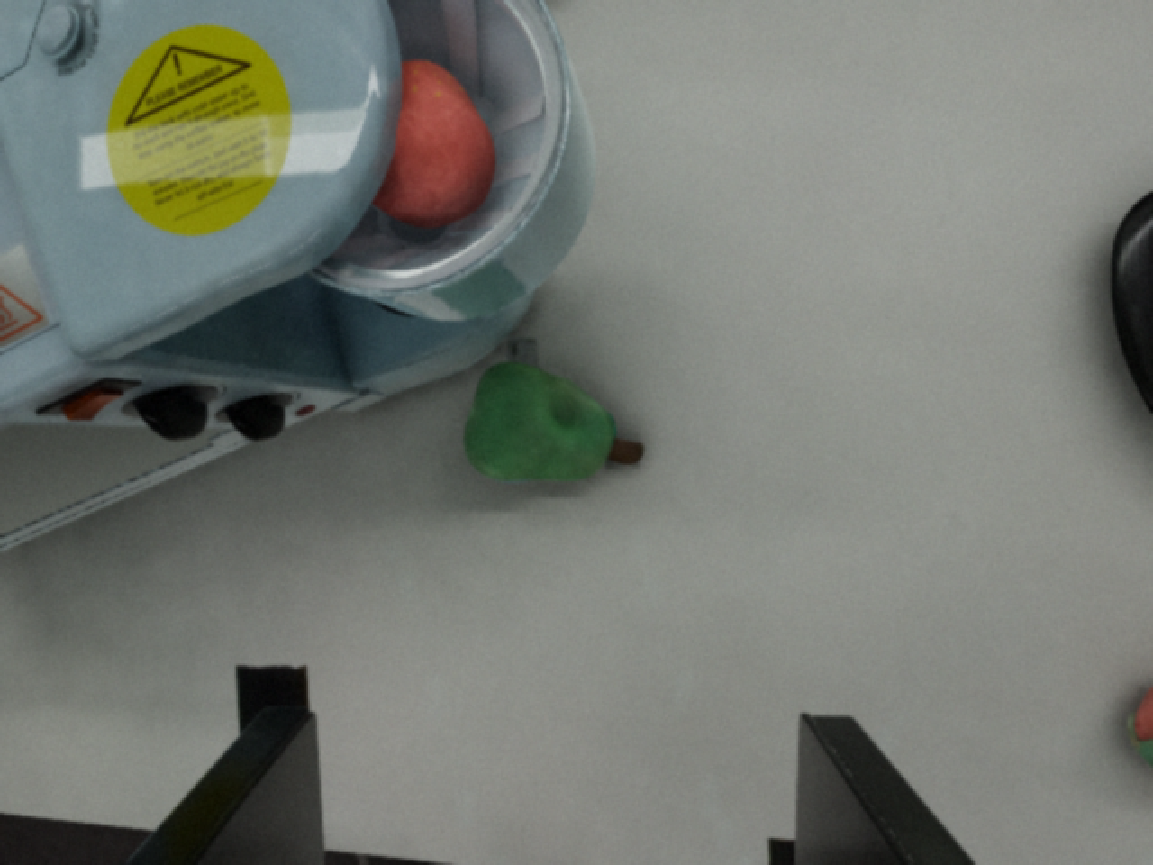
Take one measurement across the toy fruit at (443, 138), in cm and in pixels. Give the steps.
True size ~ 5.1 cm
Opposite edges: (424, 228), (456, 79)
Apparent size = sqrt((456 - 424)**2 + (228 - 79)**2) = 152 px
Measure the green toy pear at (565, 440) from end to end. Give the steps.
True size ~ 9.4 cm
Opposite edges: (472, 409), (634, 463)
Apparent size = sqrt((634 - 472)**2 + (463 - 409)**2) = 171 px
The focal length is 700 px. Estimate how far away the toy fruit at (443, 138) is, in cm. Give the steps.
Depth = focal length * true size / apparent size = 700 * 5.1 / 152 = 23.5 cm
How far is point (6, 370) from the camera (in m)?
0.236
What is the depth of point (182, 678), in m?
0.453
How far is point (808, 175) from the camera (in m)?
0.380
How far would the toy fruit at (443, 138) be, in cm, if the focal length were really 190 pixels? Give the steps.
Depth = focal length * true size / apparent size = 190 * 5.1 / 152 = 6.4 cm
